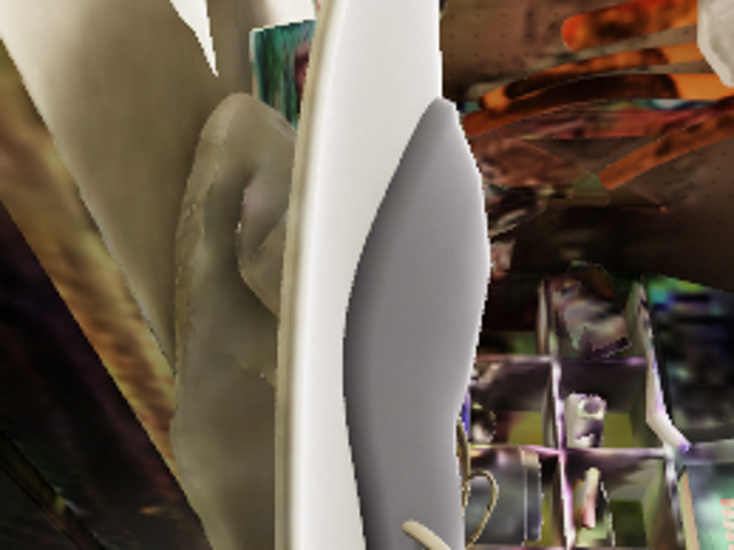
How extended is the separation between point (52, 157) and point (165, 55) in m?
0.081

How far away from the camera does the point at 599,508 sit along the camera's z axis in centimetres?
101.5

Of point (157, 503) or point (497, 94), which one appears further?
point (497, 94)

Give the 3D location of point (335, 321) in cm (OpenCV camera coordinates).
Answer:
(-0.7, 1.1, 20.5)

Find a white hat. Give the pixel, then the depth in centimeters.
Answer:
(349, 435), 21.5 centimeters

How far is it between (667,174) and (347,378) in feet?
3.105

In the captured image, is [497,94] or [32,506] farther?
[497,94]

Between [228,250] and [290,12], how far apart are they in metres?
0.247

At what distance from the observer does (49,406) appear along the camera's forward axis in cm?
30.2

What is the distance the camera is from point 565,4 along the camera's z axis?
88.9 cm

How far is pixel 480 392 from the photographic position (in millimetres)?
1175

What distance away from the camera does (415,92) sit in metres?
0.248

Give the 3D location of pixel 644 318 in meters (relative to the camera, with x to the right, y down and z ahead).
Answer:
(0.335, 0.053, 1.119)

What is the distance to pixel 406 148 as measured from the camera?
24.2 centimetres

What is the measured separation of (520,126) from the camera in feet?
3.274

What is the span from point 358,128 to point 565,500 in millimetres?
877

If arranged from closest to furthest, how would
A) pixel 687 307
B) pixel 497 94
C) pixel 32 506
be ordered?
pixel 32 506
pixel 497 94
pixel 687 307

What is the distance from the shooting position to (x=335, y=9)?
5.93 inches
